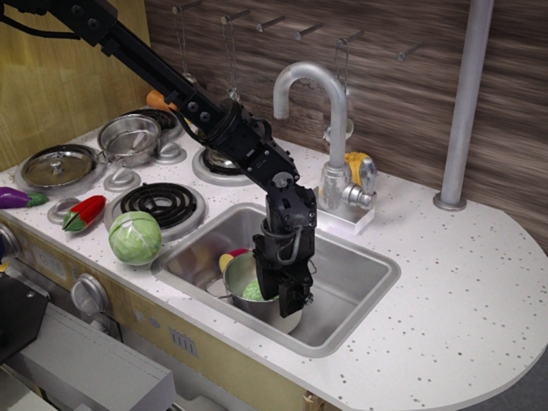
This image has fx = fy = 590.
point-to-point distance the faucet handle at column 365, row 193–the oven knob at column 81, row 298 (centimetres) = 37.8
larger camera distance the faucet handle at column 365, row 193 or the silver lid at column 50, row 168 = silver lid
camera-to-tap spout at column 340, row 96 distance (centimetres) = 67.3
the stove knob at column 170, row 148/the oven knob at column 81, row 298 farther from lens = stove knob
